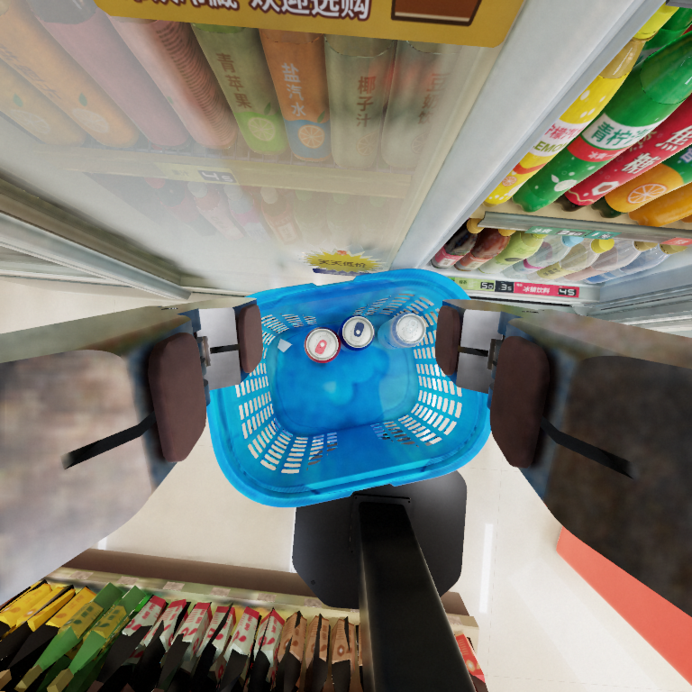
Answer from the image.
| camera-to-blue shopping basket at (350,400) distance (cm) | 64 |
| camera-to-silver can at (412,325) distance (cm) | 50 |
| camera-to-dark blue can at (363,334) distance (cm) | 49 |
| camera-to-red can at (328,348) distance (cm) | 48 |
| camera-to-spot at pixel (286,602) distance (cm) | 94 |
